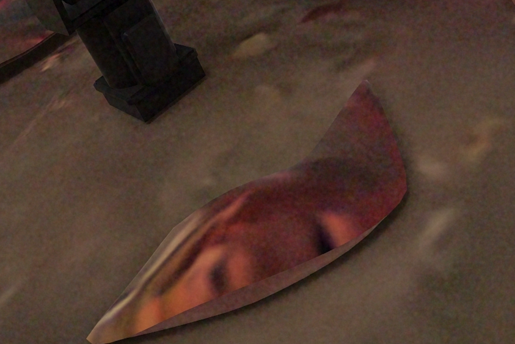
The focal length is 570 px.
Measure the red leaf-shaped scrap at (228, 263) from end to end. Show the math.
Physical span ≈ 15.0 cm
Endpoints: (136, 335), (394, 135)
Span in pixels = sqrt((394 - 136)^2 + (335 - 135)^2) = 326 px
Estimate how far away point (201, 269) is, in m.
0.23
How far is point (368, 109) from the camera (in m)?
0.29
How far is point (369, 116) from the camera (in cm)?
28.9
